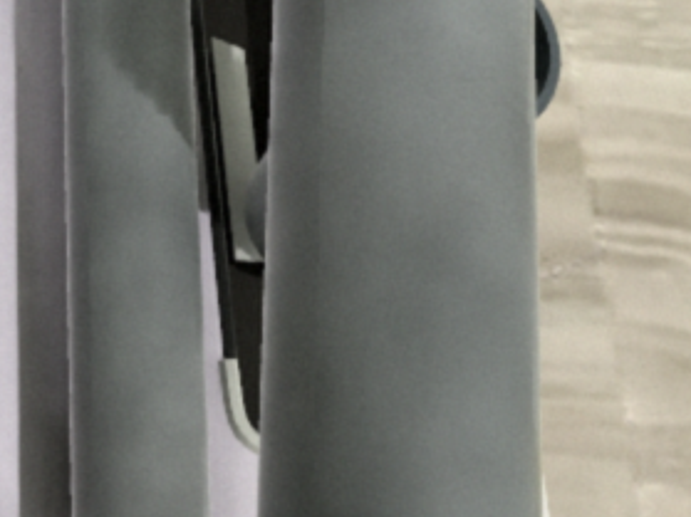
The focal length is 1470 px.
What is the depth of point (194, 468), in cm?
23.1
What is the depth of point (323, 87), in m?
0.136
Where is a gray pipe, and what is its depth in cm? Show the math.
Position in the image: (125, 486)
Edge pixels: (67, 267), (200, 262)
Apparent span = sqrt((200 - 67)**2 + (267 - 262)**2) = 133 px
Actual span ~ 2.1 cm
Distance = focal length * actual span / apparent span = 1470 * 2.1 / 133 = 23.2 cm
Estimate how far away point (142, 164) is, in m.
0.238
